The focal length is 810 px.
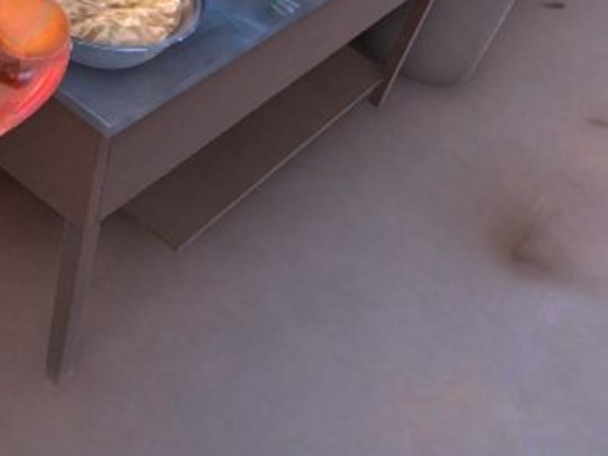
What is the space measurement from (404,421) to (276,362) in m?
0.287

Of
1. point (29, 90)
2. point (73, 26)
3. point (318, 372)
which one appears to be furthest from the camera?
point (318, 372)

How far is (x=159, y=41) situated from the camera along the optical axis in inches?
39.81

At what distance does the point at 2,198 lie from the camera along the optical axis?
172.9 cm

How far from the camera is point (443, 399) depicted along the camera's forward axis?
172.5 centimetres

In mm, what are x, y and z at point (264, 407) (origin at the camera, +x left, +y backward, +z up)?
(70, -1604, -342)

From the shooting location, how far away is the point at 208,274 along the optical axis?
5.754ft

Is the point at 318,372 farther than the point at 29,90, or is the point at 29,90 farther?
the point at 318,372

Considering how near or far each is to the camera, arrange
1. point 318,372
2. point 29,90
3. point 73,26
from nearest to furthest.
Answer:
point 29,90, point 73,26, point 318,372

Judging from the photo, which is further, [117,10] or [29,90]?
[117,10]

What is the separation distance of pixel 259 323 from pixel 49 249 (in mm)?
437

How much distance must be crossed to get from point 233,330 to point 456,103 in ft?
3.479

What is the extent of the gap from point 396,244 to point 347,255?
0.140 m

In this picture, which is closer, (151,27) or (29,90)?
(29,90)

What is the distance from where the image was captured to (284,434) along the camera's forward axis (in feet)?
5.190

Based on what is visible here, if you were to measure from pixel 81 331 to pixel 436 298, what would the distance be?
2.543 feet

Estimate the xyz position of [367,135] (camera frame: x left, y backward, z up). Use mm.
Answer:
(-172, -2157, 248)

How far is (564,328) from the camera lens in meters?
1.944

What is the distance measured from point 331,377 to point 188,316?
31.4 cm

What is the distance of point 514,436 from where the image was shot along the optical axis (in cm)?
171.8

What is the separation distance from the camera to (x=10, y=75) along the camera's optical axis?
0.863 metres

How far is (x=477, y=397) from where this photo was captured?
1.751 meters

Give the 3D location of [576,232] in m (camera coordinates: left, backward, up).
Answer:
(-0.755, -2.171, -0.014)
